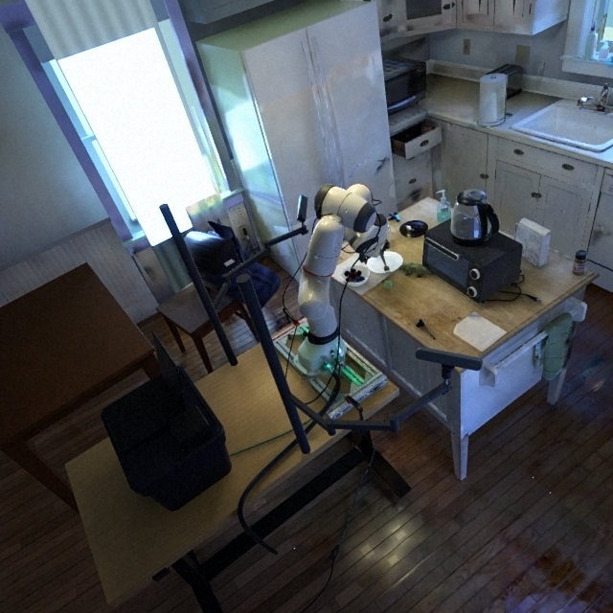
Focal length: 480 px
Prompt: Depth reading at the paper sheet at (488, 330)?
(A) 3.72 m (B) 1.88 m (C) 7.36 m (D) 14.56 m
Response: B

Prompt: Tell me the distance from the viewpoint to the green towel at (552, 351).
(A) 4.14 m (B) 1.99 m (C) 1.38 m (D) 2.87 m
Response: B

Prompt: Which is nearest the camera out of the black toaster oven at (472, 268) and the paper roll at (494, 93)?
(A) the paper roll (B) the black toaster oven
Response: B

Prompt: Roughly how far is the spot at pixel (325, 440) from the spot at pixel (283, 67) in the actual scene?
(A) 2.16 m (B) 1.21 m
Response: A

